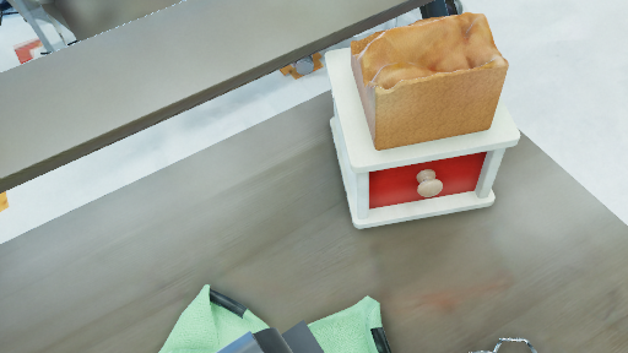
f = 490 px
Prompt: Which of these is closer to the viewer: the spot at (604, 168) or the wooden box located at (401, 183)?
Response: The wooden box located at (401, 183)

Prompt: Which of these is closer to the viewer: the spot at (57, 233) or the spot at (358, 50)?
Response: The spot at (358, 50)

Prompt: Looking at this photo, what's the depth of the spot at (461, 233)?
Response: 491 millimeters

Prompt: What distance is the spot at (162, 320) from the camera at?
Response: 465 millimeters

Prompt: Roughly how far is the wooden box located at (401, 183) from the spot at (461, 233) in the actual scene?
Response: 82 millimeters

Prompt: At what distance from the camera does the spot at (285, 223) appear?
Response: 515 millimeters

